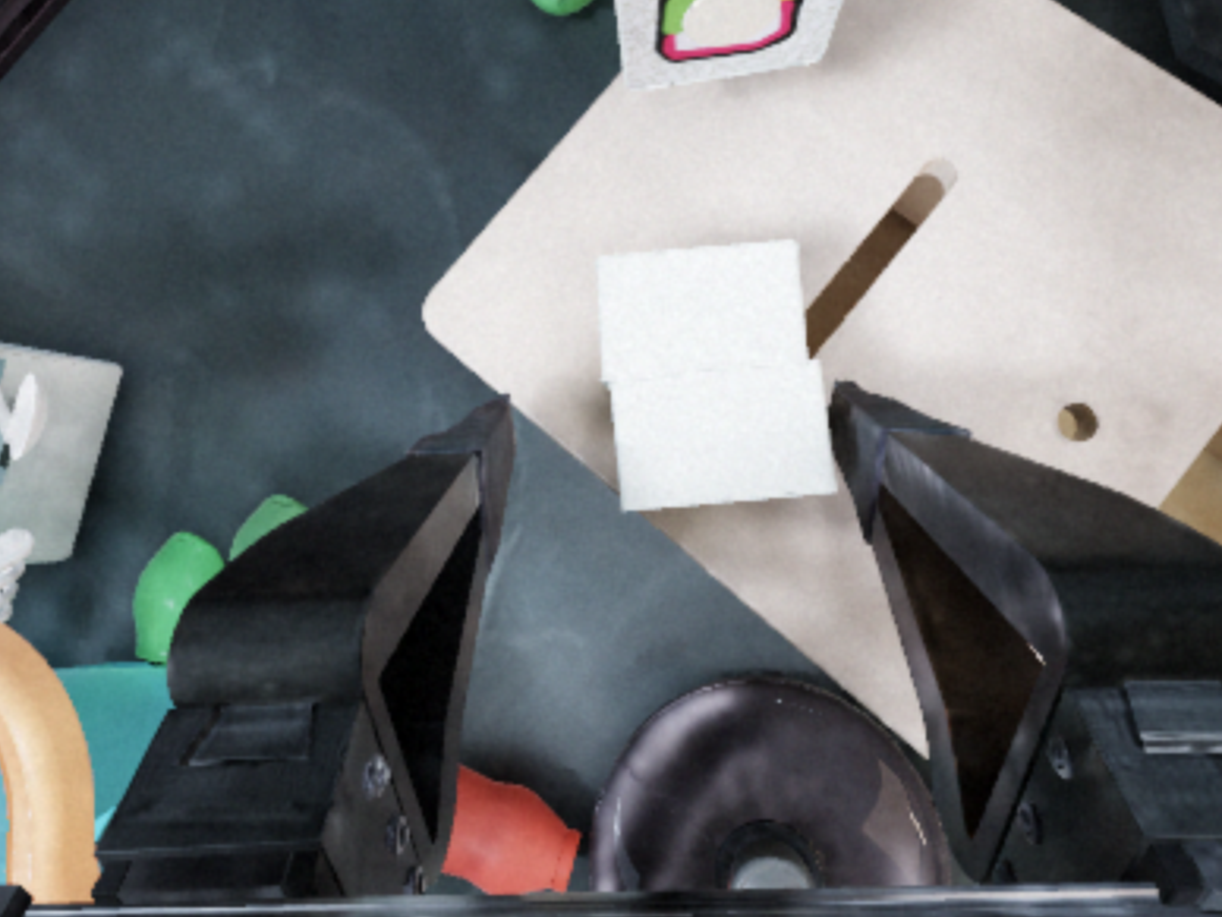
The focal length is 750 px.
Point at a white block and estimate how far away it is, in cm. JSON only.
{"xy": [659, 449], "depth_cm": 12.6}
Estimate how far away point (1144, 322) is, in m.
0.157
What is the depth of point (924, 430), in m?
0.117
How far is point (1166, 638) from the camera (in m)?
0.071
